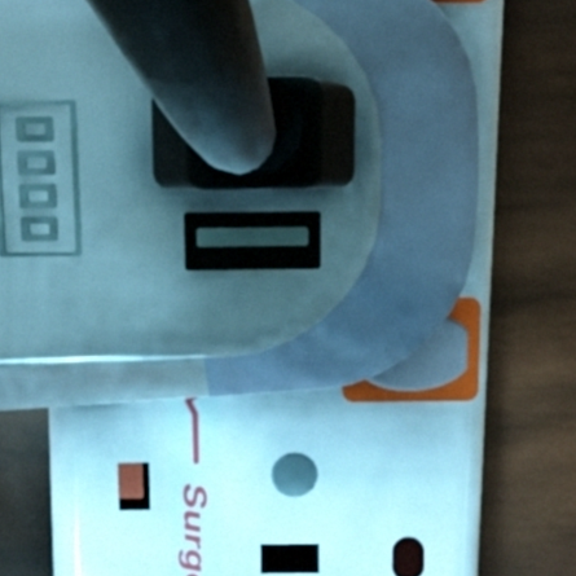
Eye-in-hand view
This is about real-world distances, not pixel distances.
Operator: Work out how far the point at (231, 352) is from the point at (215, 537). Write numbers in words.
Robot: forty-nine millimetres
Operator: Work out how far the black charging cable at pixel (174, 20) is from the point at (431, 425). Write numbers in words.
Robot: one hundred seven millimetres
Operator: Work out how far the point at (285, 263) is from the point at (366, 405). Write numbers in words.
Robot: forty-five millimetres
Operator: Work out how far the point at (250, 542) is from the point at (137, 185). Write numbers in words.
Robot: sixty-three millimetres
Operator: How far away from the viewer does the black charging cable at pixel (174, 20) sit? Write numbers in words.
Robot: twenty-three millimetres
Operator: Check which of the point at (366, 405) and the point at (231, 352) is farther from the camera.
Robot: the point at (366, 405)
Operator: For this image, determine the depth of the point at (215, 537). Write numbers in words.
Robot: one hundred twenty-five millimetres
